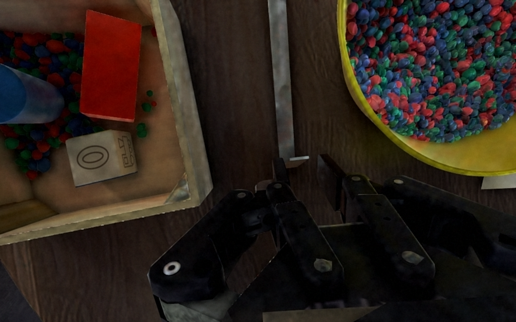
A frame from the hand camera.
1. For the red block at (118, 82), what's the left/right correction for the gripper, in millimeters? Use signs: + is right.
-114
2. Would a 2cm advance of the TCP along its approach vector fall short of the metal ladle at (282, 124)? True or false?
True
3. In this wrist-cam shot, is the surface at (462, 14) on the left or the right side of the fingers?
right
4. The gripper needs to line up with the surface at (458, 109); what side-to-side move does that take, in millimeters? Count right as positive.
117
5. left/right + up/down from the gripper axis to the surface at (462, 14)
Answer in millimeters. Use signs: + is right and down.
[124, -100]
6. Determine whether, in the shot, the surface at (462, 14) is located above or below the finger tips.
Above
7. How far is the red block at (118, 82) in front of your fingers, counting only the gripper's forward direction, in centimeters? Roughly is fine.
1
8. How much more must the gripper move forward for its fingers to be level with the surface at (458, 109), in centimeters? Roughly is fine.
2
